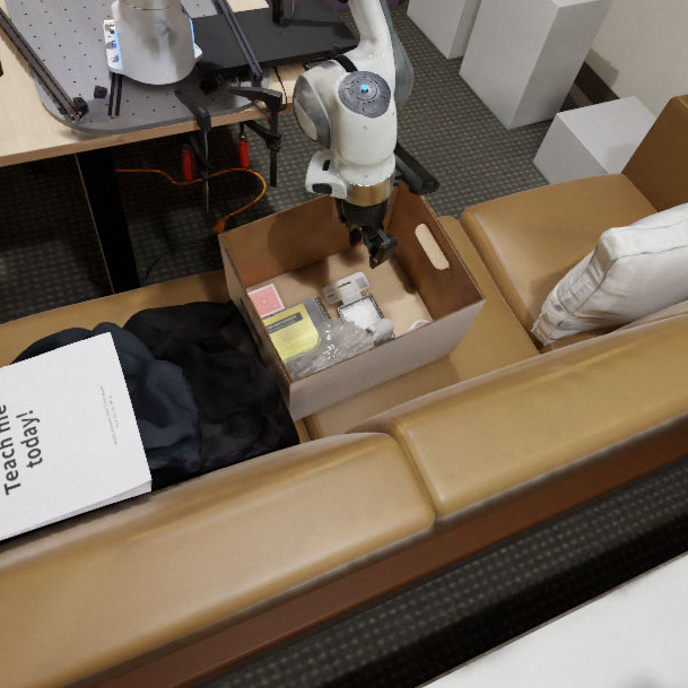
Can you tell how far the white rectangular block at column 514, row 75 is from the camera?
2.44 m
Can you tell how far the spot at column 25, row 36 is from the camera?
1.31 m
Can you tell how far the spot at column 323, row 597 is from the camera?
1.26 m
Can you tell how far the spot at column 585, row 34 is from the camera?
2.33 m
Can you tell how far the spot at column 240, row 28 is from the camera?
1.37 m
